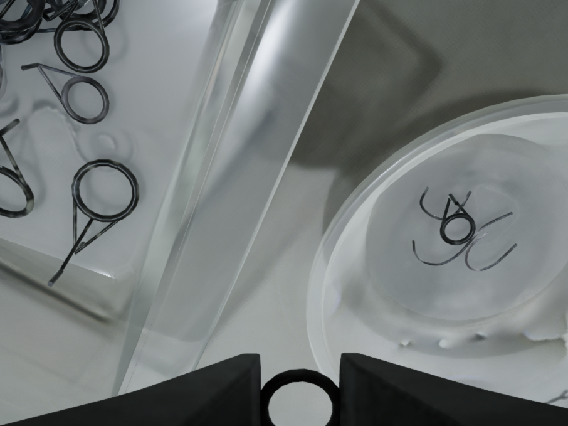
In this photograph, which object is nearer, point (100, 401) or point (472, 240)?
point (100, 401)

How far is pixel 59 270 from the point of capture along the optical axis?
153 millimetres

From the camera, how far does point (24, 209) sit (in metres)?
0.170

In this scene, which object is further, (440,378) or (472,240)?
(472,240)

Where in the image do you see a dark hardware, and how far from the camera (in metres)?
(101, 32), 0.136 metres

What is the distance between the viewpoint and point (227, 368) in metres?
0.049

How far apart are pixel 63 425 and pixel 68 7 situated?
0.445ft

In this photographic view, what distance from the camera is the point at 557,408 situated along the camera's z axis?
29 mm

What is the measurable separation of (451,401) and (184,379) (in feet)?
0.073

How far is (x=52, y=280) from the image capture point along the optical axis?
146 millimetres

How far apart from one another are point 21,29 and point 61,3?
0.015 metres

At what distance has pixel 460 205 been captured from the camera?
164 mm

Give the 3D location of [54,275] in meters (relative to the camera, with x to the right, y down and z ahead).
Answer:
(-0.070, 0.019, 0.150)

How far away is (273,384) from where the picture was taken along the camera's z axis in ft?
0.216

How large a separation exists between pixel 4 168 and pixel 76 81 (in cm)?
3.9

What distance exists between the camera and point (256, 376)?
58 millimetres

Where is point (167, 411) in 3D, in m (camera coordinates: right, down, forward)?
(-0.007, 0.012, 0.028)

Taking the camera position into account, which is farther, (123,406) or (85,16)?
(85,16)
